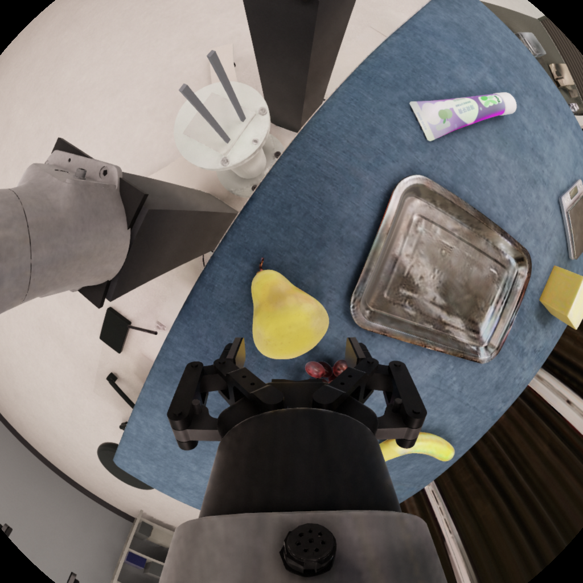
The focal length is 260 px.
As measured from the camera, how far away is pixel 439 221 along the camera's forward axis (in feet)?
0.871

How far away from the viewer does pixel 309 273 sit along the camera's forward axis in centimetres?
28.4

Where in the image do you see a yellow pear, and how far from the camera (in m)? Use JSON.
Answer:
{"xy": [280, 336], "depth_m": 0.220}

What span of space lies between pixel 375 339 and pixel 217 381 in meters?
0.213

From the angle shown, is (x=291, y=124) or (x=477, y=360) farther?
(x=291, y=124)

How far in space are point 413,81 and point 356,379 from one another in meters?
0.335

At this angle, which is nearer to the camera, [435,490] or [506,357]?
[506,357]

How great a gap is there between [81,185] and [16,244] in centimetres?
10.0

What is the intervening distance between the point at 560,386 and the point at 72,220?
0.936 m

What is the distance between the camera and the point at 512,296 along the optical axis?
28.8cm

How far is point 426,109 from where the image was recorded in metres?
0.222

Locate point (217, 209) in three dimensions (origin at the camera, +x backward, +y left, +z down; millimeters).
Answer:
(-592, 181, -199)

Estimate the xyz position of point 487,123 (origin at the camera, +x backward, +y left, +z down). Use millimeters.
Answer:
(-227, -266, -228)

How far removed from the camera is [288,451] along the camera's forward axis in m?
0.070

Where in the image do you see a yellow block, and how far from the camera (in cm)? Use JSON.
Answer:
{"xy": [558, 302], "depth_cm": 25.9}

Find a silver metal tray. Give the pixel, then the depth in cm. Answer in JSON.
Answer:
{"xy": [431, 296], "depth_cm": 29.1}

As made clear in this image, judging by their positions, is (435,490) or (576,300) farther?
(435,490)

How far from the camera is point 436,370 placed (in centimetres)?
32.6

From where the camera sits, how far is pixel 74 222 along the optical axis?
18.0 cm

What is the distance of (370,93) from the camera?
0.225 metres
